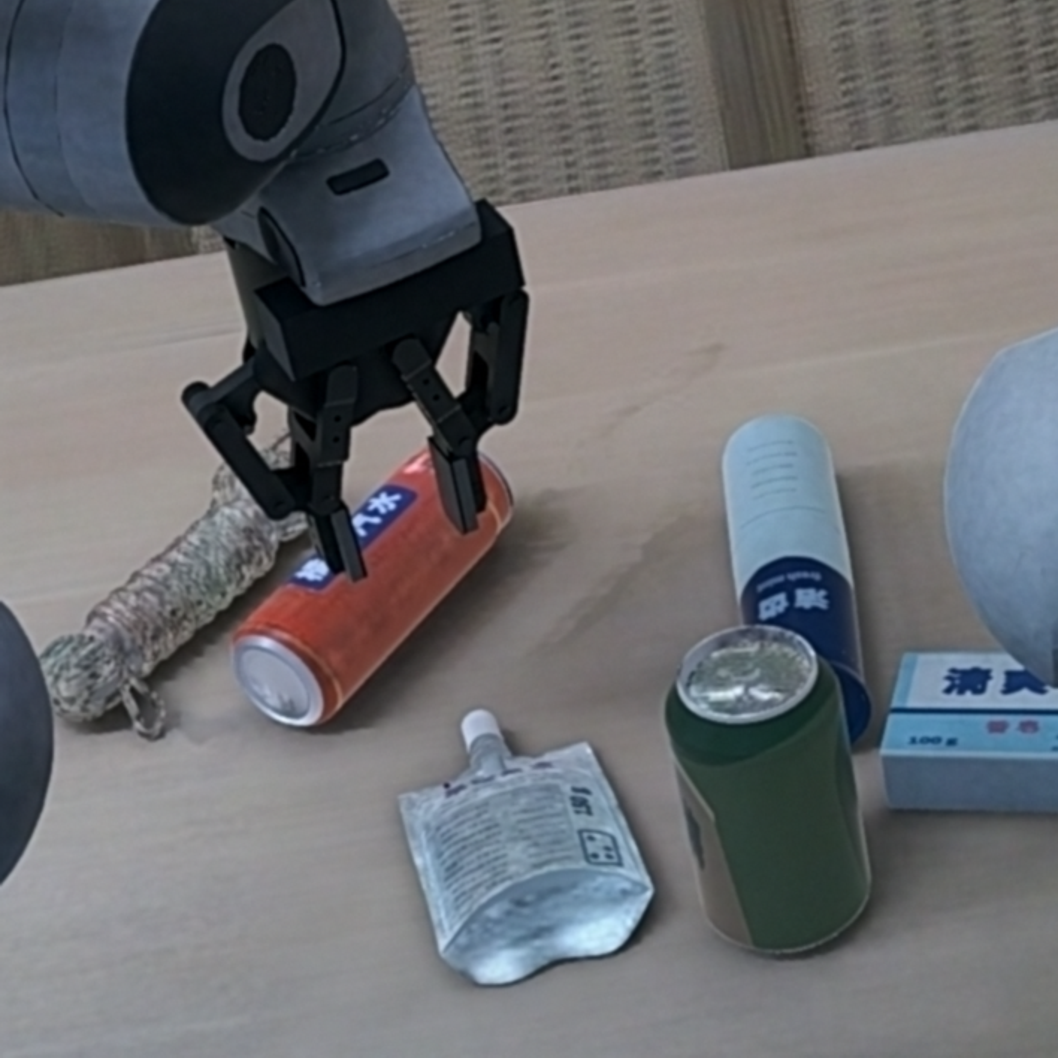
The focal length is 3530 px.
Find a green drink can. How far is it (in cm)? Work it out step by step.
Location: (732, 703)
Edge pixels: (739, 627), (793, 950)
Size in pixels = sqrt((793 - 739)^2 + (950 - 627)^2) = 327 px
Physical size ≈ 12.3 cm
Distance = focal length * physical size / size in pixels = 3530 * 12.3 / 327 = 132.8 cm
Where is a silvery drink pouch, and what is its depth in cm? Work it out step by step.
Location: (489, 837)
Edge pixels: (421, 881), (624, 821)
Size in pixels = sqrt((624 - 421)^2 + (881 - 821)^2) = 212 px
Physical size ≈ 8.2 cm
Distance = focal length * physical size / size in pixels = 3530 * 8.2 / 212 = 136.5 cm
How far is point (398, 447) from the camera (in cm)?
162.9
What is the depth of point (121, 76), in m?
1.11
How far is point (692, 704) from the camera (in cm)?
127.0
